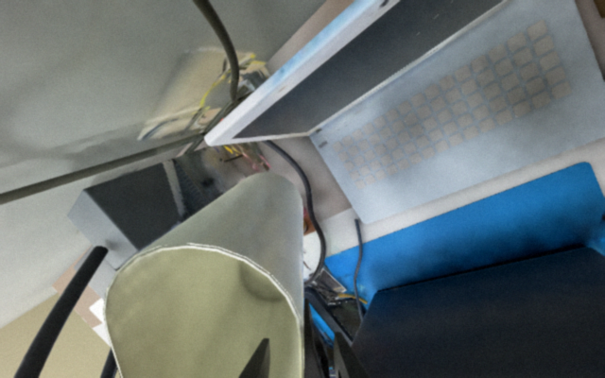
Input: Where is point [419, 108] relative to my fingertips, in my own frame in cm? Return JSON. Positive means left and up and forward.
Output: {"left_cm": -16.6, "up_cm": 12.9, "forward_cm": 25.9}
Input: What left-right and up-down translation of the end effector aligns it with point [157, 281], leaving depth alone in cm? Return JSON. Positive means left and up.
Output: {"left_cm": 7.7, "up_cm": 2.6}
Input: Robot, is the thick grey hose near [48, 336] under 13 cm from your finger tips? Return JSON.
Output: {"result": false}
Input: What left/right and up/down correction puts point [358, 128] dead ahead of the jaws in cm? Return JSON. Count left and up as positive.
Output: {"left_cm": -8.9, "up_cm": 10.0}
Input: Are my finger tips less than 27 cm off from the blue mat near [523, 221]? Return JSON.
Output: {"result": false}
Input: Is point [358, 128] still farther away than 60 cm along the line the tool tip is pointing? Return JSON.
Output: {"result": false}
